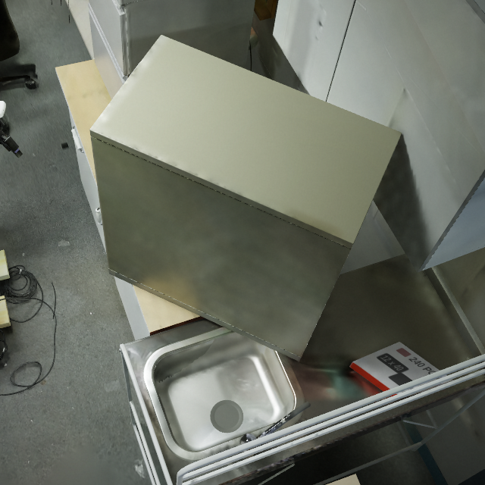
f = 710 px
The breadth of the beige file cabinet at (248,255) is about 0.71 m.
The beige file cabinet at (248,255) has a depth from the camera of 1.93 m.
